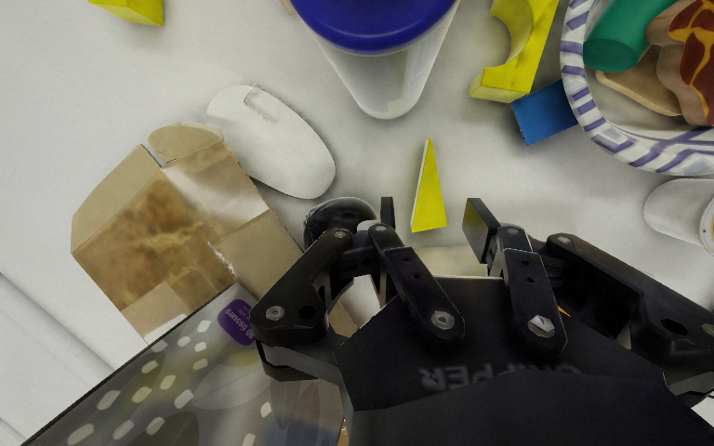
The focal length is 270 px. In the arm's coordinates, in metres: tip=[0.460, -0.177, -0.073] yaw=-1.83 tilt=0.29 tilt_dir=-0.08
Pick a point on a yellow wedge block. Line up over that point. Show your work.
Yellow wedge block: at (432, 203)
Where the gripper would land: (424, 205)
Error right in the picture ≈ 0.006 m
Error up in the picture ≈ 0.002 m
Picture right, in the arm's axes = (cos(yaw), sin(yaw)) = (cos(-1.83), sin(-1.83)) = (-0.256, -0.967)
Picture up, in the arm's axes = (-sin(yaw), cos(yaw)) = (0.967, -0.256)
Move = error right × picture right + error up × picture up = 0.006 × (-0.256, -0.967) + 0.002 × (0.967, -0.256) = (0.000, -0.006) m
Goal = tip + move = (0.460, -0.177) + (0.000, -0.006) = (0.460, -0.183) m
Distance to move = √(0.000² + (-0.006)²) = 0.006 m
Lined up to begin with (within 0.02 m)? 0.006 < 0.02, so yes
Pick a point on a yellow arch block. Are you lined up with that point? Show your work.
Yellow arch block: at (502, 79)
Where the gripper would land: (424, 205)
Error right in the picture ≈ 0.041 m
Error up in the picture ≈ 0.076 m
Picture right, in the arm's axes = (cos(yaw), sin(yaw)) = (cos(-1.83), sin(-1.83)) = (-0.256, -0.967)
Picture up, in the arm's axes = (-sin(yaw), cos(yaw)) = (0.967, -0.256)
Move = error right × picture right + error up × picture up = 0.041 × (-0.256, -0.967) + 0.076 × (0.967, -0.256) = (0.063, -0.059) m
Goal = tip + move = (0.460, -0.177) + (0.063, -0.059) = (0.523, -0.236) m
Distance to move = √(0.063² + (-0.059)²) = 0.086 m
Lined up (within 0.02 m)? 0.086 ≥ 0.02, so no
